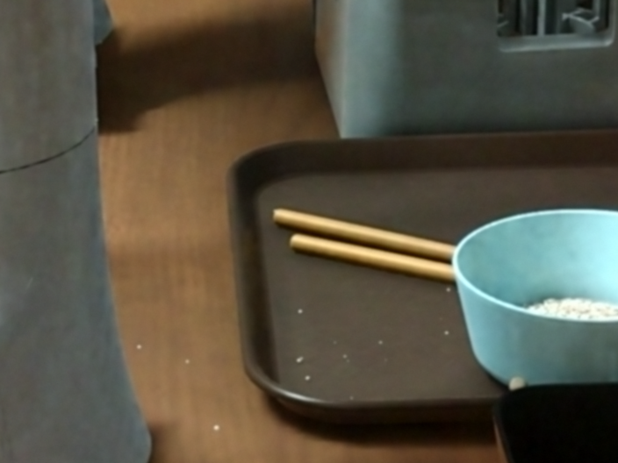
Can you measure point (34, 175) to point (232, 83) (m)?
0.57 meters or so.
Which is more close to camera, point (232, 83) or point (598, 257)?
Should be point (598, 257).
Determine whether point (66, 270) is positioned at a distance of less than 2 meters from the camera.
Yes
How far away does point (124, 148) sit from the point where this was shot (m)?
It's roughly 1.48 meters from the lens.
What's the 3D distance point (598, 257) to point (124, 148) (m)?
Roughly 0.31 meters.
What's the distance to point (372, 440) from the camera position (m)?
I'd estimate 1.18 meters.
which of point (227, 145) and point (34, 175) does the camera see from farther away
Probably point (227, 145).
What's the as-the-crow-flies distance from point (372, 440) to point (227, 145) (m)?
Approximately 0.34 meters.
